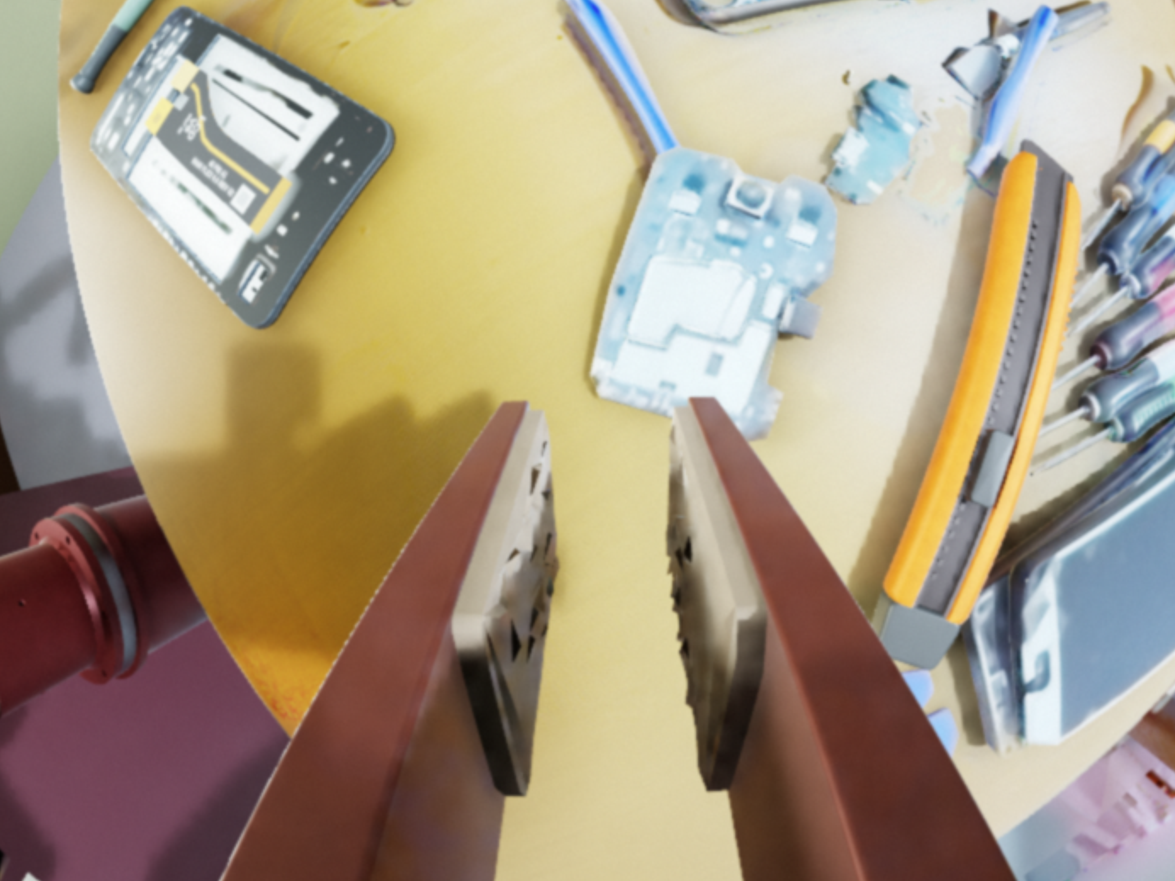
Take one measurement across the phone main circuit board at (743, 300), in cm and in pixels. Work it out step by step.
Physical size: about 5.2 cm
Opposite edges: (618, 263), (818, 322)
Size in pixels = sqrt((818 - 618)^2 + (322 - 263)^2) = 209 px
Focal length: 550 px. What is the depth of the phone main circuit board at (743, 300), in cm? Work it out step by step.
Depth = focal length * physical size / size in pixels = 550 * 5.2 / 209 = 13.7 cm
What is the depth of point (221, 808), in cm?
52.4
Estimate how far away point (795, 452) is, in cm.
14.1
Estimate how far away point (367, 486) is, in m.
0.15
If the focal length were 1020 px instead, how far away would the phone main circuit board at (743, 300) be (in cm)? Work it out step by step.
Depth = focal length * physical size / size in pixels = 1020 * 5.2 / 209 = 25.4 cm
